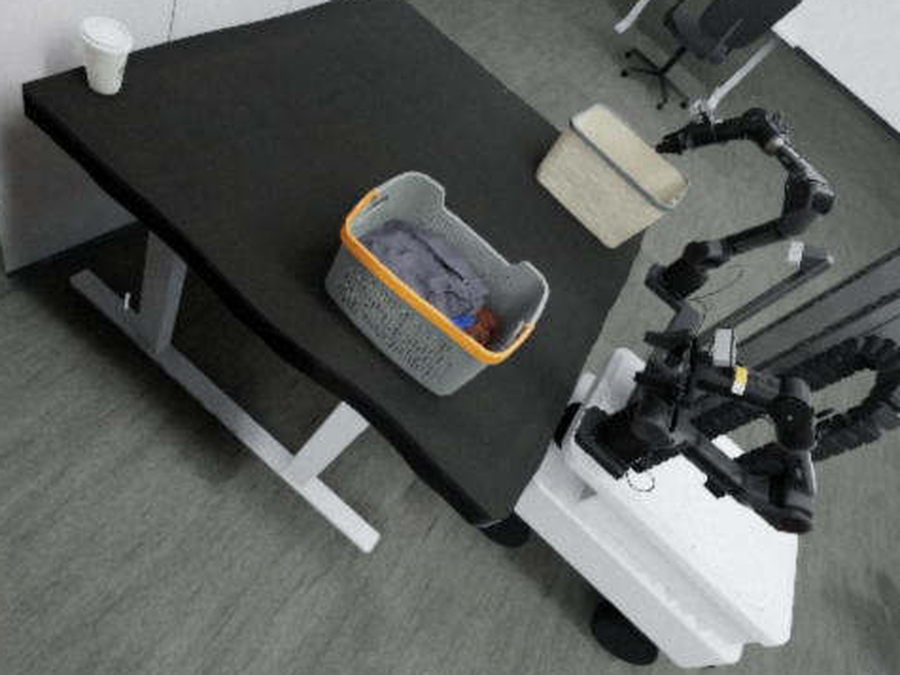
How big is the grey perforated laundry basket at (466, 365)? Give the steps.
Physical span ≈ 36.8 cm
Edge pixels: (350, 214), (510, 354)
Apparent span = sqrt((510 - 350)^2 + (354 - 214)^2) = 213 px
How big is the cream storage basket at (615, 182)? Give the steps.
Physical span ≈ 33.8 cm
Edge pixels: (563, 131), (655, 220)
Apparent span = sqrt((655 - 563)^2 + (220 - 131)^2) = 128 px
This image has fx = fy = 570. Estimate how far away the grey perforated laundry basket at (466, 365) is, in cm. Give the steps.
Distance from the camera = focal length * physical span / apparent span = 570 * 36.8 / 213 = 98.5 cm
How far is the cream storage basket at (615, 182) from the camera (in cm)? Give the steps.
Distance from the camera = focal length * physical span / apparent span = 570 * 33.8 / 128 = 150.5 cm
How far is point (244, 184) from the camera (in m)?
1.145
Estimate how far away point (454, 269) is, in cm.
114.2
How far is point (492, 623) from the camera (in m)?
1.653
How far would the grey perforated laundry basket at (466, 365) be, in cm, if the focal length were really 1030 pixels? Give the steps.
Distance from the camera = focal length * physical span / apparent span = 1030 * 36.8 / 213 = 178.0 cm
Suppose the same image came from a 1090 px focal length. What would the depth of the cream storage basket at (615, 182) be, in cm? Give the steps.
Distance from the camera = focal length * physical span / apparent span = 1090 * 33.8 / 128 = 287.8 cm
